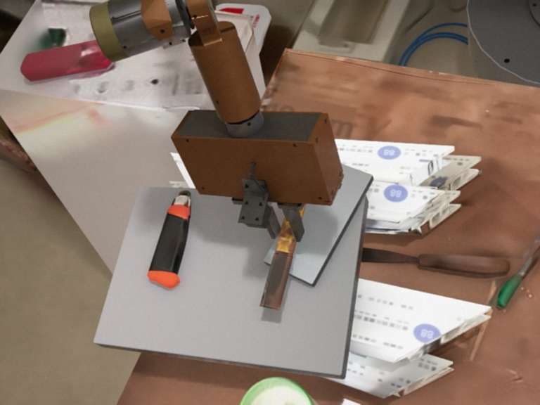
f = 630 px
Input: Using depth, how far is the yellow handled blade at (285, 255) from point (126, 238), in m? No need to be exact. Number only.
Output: 0.25
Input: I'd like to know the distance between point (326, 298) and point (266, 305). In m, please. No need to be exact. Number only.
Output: 0.07
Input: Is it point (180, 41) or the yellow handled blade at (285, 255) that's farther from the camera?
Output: yellow handled blade at (285, 255)
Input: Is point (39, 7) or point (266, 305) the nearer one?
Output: point (266, 305)
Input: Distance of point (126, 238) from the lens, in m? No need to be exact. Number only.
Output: 0.84
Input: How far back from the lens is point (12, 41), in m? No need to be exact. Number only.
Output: 1.22
